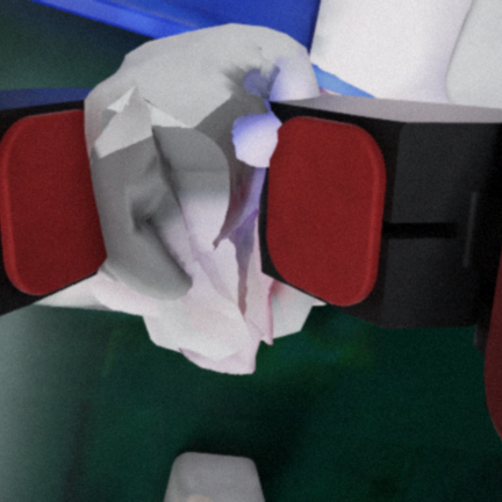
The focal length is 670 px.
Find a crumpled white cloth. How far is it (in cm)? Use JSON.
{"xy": [203, 191], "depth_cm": 13.4}
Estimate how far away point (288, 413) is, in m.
0.382
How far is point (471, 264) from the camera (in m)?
0.120
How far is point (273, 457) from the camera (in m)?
0.394
